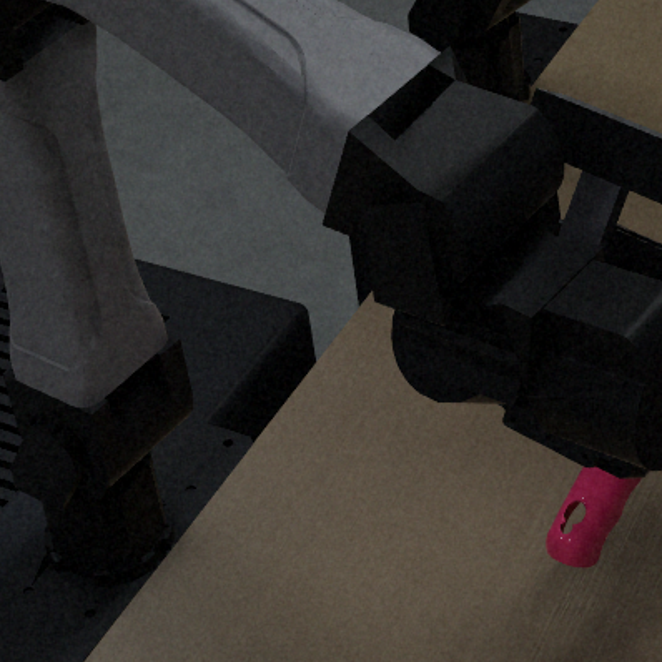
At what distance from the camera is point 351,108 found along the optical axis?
88.5cm

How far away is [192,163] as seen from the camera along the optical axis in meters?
2.801

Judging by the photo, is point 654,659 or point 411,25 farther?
point 411,25

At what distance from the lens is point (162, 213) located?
273.0 cm

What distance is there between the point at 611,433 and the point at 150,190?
6.288 ft

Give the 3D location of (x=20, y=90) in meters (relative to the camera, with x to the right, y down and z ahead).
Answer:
(-0.137, -0.106, 1.021)

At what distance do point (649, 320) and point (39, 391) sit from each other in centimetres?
37.9

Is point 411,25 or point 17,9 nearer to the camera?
point 17,9

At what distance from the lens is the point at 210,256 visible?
8.715ft

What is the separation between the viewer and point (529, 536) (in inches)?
48.38

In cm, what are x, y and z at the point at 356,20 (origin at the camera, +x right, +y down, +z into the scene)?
(1.0, -12.2, 91.4)

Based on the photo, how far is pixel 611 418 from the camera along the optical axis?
0.887m

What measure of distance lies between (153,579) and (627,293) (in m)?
0.428

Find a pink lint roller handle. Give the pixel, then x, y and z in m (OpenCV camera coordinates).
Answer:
(604, 488), at (0.125, 0.072, 1.074)

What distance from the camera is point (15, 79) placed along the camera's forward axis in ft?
3.335

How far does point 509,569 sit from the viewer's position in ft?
3.978

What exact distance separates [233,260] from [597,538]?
5.241 ft

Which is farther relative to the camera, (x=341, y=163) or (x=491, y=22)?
(x=491, y=22)
